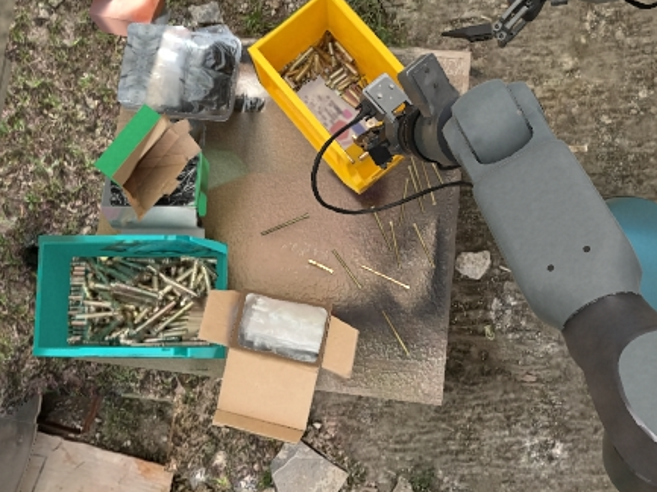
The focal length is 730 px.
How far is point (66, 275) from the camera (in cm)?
102.5
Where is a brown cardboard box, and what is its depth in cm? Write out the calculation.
Position in the image: (248, 384)
Opposite edges: (257, 435), (287, 296)
Size in the image = √((287 - 257)² + (435 - 296)²) = 142 px
True size ≈ 19.1 cm
Depth = focal length · true size / size in the image = 730 · 19.1 / 142 = 98.2 cm
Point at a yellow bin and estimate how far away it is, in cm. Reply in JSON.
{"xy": [357, 34], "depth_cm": 99.3}
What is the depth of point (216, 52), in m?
1.05
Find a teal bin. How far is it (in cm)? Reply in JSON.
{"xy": [53, 312], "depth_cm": 98.9}
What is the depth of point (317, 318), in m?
0.97
